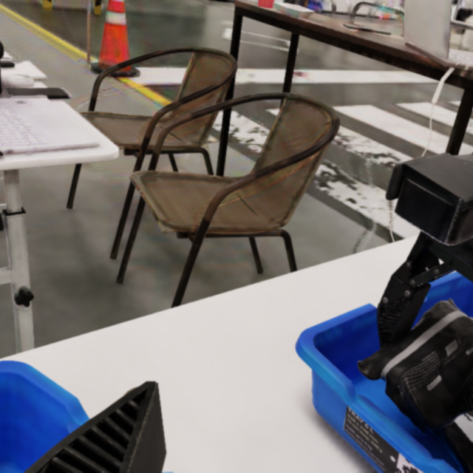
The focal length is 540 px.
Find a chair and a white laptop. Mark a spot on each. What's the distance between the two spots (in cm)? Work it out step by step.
Chair: pixel (236, 204), depth: about 176.1 cm
White laptop: pixel (17, 126), depth: about 117.6 cm
Offset in the image plane: about 44.6 cm
Depth offset = 176.1 - 117.6 = 58.5 cm
Straight-line distance = sqrt(offset in the image plane^2 + depth offset^2) = sqrt(44.6^2 + 58.5^2) = 73.6 cm
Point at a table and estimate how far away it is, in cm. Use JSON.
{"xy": [23, 321], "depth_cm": 130.9}
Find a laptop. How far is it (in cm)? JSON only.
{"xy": [429, 32], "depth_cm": 146.3}
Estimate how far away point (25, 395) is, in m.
0.390
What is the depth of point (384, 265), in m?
0.800
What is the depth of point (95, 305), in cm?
183.2
